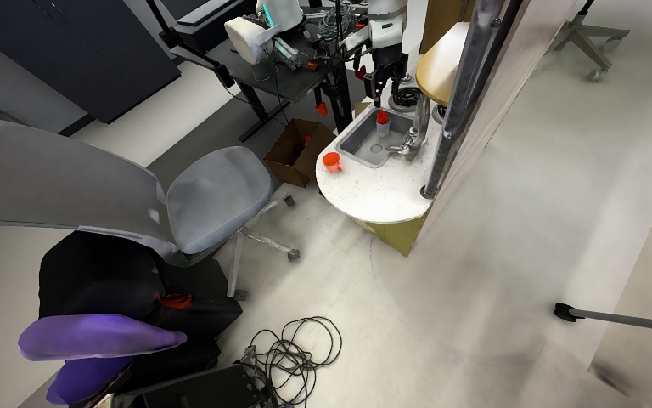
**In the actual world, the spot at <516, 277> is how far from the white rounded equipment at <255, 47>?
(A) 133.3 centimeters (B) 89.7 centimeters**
A

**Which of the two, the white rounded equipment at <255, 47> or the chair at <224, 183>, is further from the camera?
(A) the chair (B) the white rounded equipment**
A

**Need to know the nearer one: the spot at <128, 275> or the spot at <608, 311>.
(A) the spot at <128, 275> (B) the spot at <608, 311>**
A

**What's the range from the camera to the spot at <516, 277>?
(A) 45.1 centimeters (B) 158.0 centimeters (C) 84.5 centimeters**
C

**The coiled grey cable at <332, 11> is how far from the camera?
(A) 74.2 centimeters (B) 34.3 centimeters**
A

